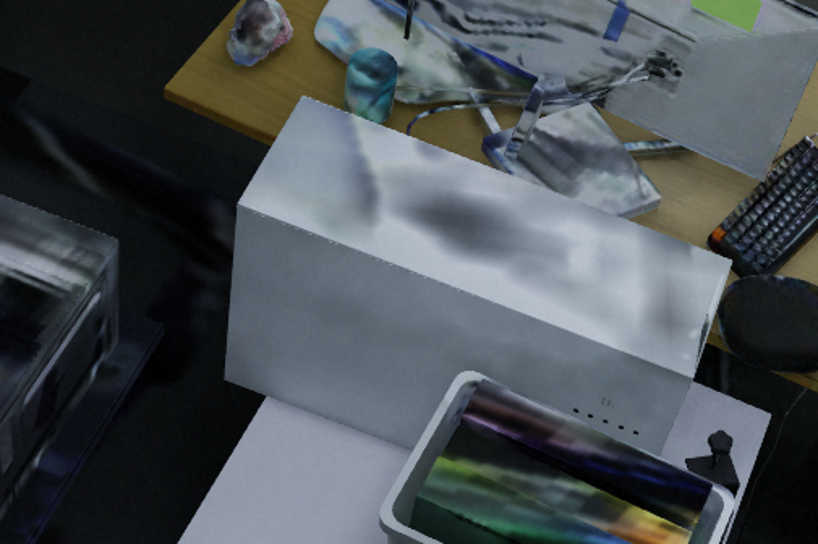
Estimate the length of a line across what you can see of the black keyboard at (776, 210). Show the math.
Actual span ≈ 12.9 cm
Endpoints: (754, 188), (808, 242)
Span in pixels = √((808 − 754)² + (242 − 188)²) = 76 px
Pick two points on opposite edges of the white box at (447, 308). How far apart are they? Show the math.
Actual span ≈ 66.4 cm
Endpoints: (235, 226), (684, 399)
Span in pixels = √((684 − 235)² + (399 − 226)²) = 481 px
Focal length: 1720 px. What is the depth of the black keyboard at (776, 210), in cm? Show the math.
Distance from the camera = focal length × actual span / span in pixels = 1720 × 12.9 / 76 = 291.9 cm
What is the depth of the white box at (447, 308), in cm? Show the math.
Distance from the camera = focal length × actual span / span in pixels = 1720 × 66.4 / 481 = 237.4 cm
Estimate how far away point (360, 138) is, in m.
2.44
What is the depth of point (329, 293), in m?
2.41
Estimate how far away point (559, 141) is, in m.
2.90
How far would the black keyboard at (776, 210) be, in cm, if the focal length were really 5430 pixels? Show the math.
Distance from the camera = focal length × actual span / span in pixels = 5430 × 12.9 / 76 = 921.7 cm
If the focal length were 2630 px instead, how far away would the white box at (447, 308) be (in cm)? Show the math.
Distance from the camera = focal length × actual span / span in pixels = 2630 × 66.4 / 481 = 363.1 cm
